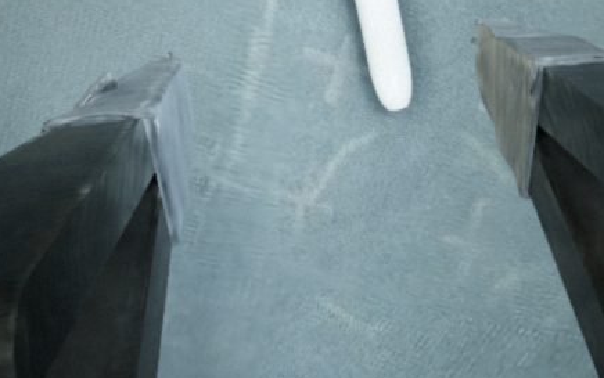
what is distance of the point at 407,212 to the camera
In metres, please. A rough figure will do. Approximately 0.27 m.
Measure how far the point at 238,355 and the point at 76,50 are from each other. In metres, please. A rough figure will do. My estimate is 0.10 m.
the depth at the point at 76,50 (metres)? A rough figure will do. About 0.24 m.
